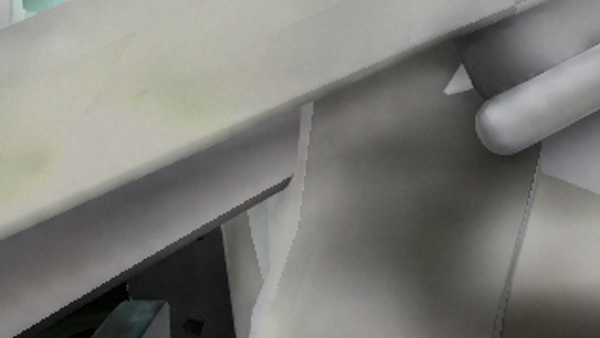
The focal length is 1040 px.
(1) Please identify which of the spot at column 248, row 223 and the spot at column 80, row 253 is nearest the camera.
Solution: The spot at column 80, row 253
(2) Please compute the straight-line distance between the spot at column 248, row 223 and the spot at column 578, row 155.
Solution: 6.7 cm
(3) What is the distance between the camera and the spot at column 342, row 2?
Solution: 16.1 cm
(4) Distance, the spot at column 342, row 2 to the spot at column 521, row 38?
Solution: 3.0 cm
